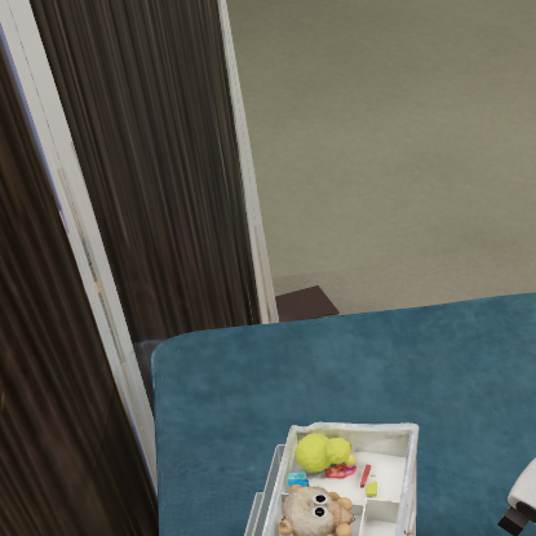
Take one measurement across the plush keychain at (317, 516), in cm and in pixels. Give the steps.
True size: about 7.5 cm
Edges: (282, 506), (349, 525)
Size in pixels = sqrt((349 - 282)^2 + (525 - 506)^2) = 70 px
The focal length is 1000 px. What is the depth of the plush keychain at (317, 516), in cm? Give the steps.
Distance from the camera = focal length * true size / size in pixels = 1000 * 7.5 / 70 = 107.1 cm
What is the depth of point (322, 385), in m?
1.510
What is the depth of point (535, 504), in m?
1.076
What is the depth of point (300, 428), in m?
1.193
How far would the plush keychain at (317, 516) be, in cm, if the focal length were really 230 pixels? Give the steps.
Distance from the camera = focal length * true size / size in pixels = 230 * 7.5 / 70 = 24.6 cm
